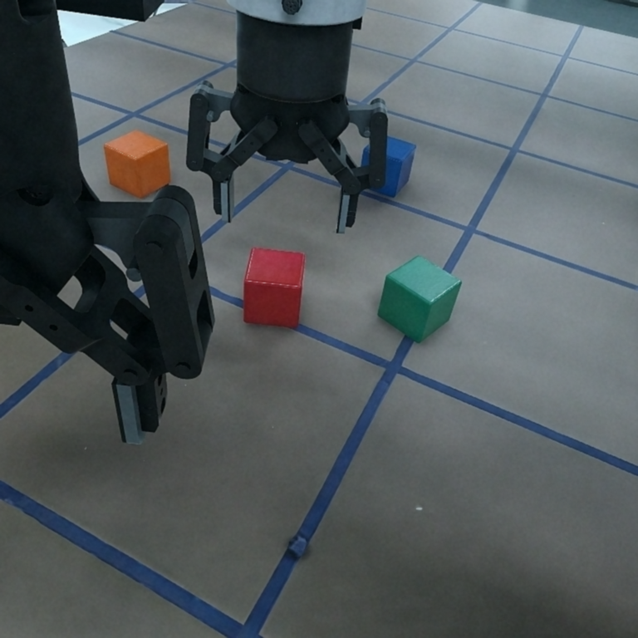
* **the orange block at pixel x=142, y=172 vs the surface at x=270, y=512 depth delta:** 24 cm
* **distant one of the green block at pixel x=432, y=294, the surface at x=292, y=536:** the green block at pixel x=432, y=294
* **the red block at pixel x=267, y=275 distance to camera:** 49 cm
* **the surface at x=190, y=573 compared to the surface at x=233, y=261, nearer:** the surface at x=190, y=573
* **camera-to-surface at x=114, y=287 distance:** 20 cm
